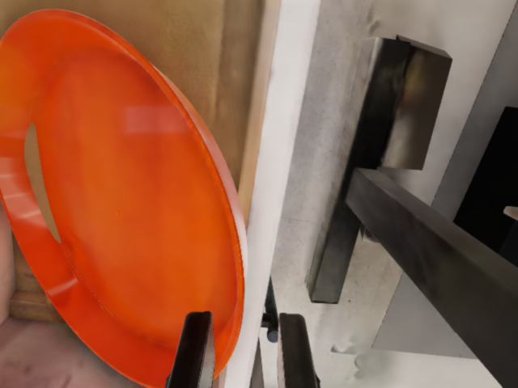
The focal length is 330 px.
> Does the end effector have to travel left to line up with the orange bowl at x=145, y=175?
Yes
> How should the TCP move vertically in its camera image, up or down, to point straight at the orange bowl?
Up
> quick check: the surface at x=148, y=13 left or right of the tool tip
Left
> How far does the TCP still need to travel forward to reach the level of the surface at x=201, y=51? Roughly is fine.
Roughly 0.11 meters
